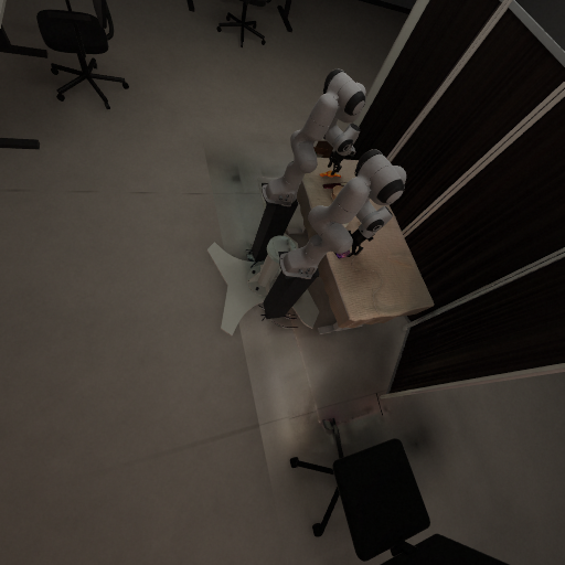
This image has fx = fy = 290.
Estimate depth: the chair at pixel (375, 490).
Approximately 4.8 ft
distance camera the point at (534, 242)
Approximately 5.1 ft
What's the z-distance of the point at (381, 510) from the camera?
Approximately 4.7 ft
